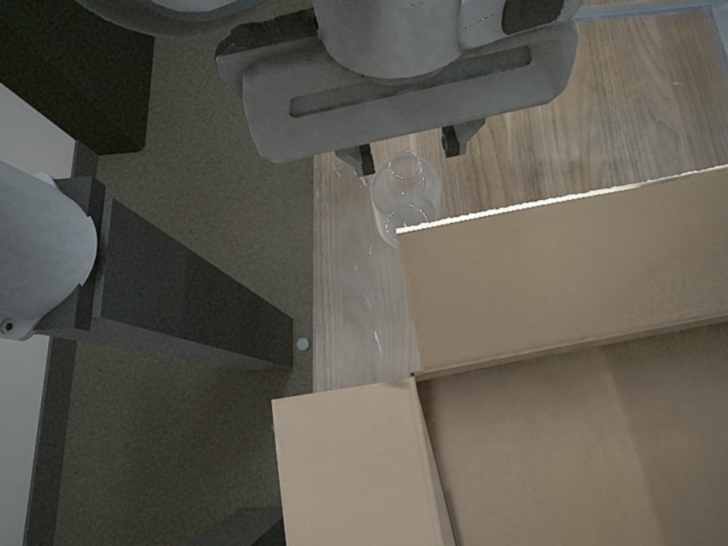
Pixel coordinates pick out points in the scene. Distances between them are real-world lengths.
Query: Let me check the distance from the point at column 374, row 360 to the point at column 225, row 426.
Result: 1.001 metres
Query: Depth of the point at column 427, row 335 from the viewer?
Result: 0.326 metres
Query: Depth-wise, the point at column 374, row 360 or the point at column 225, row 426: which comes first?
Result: The point at column 374, row 360
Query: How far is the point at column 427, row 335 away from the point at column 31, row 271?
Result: 0.386 metres
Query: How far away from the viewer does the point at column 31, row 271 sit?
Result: 0.460 metres
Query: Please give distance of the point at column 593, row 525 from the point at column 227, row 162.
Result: 1.417 metres
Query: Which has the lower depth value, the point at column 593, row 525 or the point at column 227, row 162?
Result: The point at column 593, row 525
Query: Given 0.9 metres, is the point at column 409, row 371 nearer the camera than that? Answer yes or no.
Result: Yes
